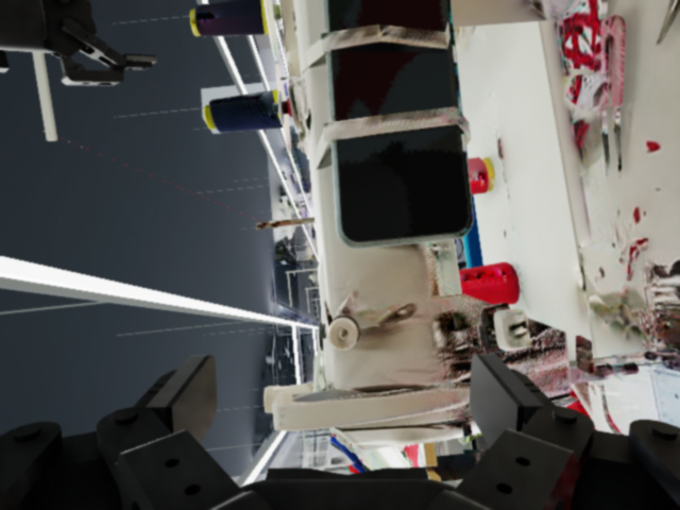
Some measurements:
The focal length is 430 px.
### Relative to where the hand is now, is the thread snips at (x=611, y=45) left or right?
The answer is right.

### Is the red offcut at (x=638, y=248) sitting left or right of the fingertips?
Right, I think.

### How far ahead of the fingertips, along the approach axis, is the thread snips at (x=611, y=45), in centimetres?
That'd be 15.9 cm.

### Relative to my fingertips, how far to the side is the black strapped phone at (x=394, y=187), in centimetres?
2.7 cm right, approximately.

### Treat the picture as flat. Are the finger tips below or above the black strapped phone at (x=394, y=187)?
The finger tips appear below the black strapped phone at (x=394, y=187) in the picture.

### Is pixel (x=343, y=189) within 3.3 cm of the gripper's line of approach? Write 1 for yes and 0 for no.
0

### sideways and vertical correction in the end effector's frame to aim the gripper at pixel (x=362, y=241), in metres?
Shift 0.010 m right and 0.037 m up.

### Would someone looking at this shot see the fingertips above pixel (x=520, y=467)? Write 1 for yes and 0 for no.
1.

